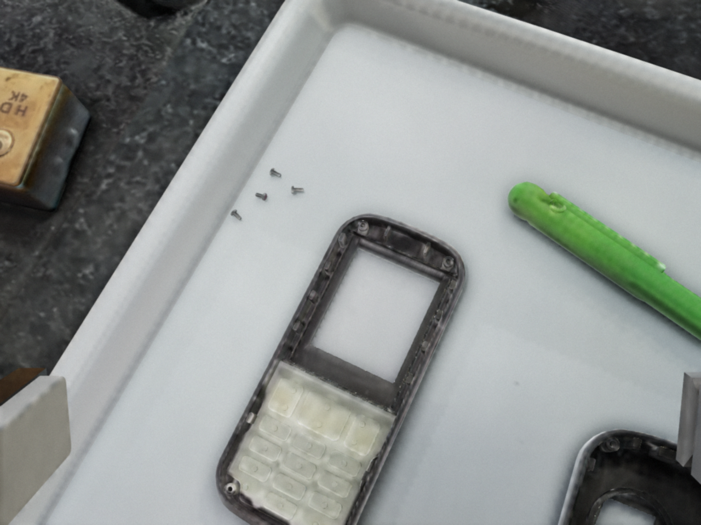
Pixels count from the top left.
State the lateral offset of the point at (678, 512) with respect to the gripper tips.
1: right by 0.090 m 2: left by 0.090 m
1

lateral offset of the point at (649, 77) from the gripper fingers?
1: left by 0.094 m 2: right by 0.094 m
2

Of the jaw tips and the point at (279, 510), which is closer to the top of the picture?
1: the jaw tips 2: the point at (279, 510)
1

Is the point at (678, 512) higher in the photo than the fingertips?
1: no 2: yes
1

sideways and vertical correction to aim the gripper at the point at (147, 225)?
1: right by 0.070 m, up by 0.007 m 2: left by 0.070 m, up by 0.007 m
2

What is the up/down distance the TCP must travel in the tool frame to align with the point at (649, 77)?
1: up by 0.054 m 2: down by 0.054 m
1

